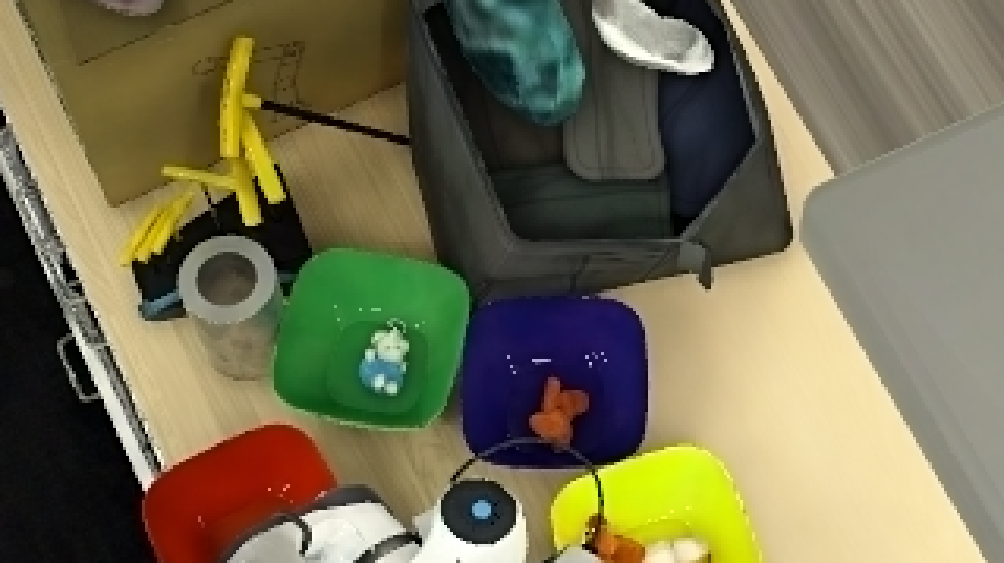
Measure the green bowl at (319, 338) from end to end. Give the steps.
Actual size ≈ 19.5 cm
Endpoints: (280, 321), (458, 357)
Apparent size = √((458 − 280)² + (357 − 321)²) = 182 px
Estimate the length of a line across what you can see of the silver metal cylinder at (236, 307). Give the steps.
Actual size ≈ 10.0 cm
Endpoints: (192, 322), (282, 292)
Apparent size = √((282 − 192)² + (322 − 292)²) = 95 px
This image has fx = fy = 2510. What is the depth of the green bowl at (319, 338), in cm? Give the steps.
Depth = focal length × actual size / apparent size = 2510 × 19.5 / 182 = 268.9 cm
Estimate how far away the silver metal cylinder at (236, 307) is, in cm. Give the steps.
Depth = focal length × actual size / apparent size = 2510 × 10.0 / 95 = 264.2 cm
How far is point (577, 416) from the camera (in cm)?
271.4
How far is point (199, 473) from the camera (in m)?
2.639
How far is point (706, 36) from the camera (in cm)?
260.7
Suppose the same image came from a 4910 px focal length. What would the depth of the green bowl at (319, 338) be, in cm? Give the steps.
Depth = focal length × actual size / apparent size = 4910 × 19.5 / 182 = 526.1 cm
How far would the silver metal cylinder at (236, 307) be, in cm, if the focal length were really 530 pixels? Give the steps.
Depth = focal length × actual size / apparent size = 530 × 10.0 / 95 = 55.8 cm
